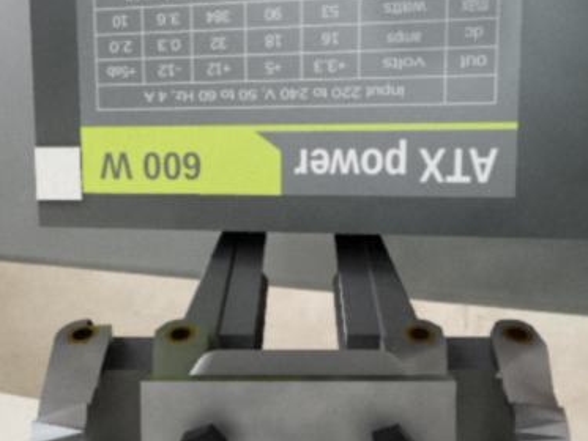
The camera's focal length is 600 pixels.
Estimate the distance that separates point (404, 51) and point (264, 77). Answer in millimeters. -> Roughly 34 millimeters
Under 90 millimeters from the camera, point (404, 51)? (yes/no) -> No
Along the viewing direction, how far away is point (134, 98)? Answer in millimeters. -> Roughly 157 millimeters
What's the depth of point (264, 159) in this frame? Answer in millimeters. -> Roughly 151 millimeters
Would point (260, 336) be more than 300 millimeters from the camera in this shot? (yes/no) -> No
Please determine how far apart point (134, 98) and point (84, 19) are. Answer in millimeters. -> Roughly 24 millimeters
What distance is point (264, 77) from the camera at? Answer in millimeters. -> Roughly 149 millimeters
